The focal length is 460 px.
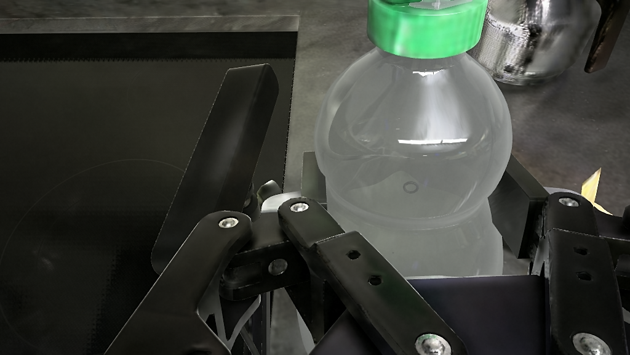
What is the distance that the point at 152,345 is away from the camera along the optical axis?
0.271 feet

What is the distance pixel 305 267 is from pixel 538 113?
544mm

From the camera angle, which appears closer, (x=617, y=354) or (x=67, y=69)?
(x=617, y=354)

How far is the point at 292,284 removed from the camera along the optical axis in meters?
0.127

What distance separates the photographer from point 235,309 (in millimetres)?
122

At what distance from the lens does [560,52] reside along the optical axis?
553mm

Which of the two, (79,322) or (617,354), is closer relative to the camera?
(617,354)

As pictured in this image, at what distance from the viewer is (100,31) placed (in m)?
0.724

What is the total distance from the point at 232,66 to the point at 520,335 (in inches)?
24.39

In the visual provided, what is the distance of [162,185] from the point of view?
1.777 ft

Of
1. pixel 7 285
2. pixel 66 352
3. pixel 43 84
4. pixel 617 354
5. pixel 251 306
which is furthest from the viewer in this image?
pixel 43 84

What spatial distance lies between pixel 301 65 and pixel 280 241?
21.83 inches

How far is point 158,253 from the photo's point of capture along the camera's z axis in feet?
0.877

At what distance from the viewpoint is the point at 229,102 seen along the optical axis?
33.3 cm

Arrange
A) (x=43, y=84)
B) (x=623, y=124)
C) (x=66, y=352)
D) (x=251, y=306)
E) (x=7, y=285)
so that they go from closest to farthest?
(x=251, y=306) → (x=66, y=352) → (x=7, y=285) → (x=623, y=124) → (x=43, y=84)

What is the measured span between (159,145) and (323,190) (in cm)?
48.4

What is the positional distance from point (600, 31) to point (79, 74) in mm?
662

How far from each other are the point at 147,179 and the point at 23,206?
0.143 metres

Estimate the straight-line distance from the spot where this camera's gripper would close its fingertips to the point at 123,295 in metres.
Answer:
0.388

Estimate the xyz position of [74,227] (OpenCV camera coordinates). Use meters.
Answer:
(-0.267, 0.055, 0.514)

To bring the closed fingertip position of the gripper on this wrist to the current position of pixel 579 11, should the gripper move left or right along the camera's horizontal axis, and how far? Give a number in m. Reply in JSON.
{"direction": "right", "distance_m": 0.268}

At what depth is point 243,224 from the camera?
11.7 centimetres

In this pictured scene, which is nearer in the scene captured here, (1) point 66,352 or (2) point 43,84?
(1) point 66,352

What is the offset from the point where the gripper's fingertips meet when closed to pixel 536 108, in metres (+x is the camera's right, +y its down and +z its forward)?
(0.248, -0.084, 0.411)

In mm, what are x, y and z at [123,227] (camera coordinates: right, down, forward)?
(-212, 55, 511)

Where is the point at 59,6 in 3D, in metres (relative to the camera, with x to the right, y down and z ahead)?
(-0.403, -0.269, 0.728)

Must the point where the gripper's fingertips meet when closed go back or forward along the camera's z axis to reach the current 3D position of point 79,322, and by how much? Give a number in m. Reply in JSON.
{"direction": "forward", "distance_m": 0.278}
